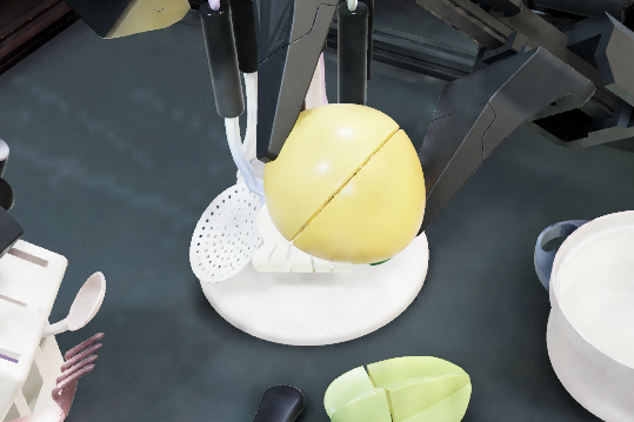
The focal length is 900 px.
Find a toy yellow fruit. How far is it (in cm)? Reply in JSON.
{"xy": [373, 196], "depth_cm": 26.8}
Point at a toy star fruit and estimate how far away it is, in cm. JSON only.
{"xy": [399, 421], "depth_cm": 43.1}
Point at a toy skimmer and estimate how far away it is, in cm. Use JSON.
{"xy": [222, 21], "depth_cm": 40.8}
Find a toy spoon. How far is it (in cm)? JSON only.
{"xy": [81, 302], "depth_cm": 42.8}
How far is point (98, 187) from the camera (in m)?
0.597
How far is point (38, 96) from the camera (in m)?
0.672
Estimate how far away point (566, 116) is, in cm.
36.6
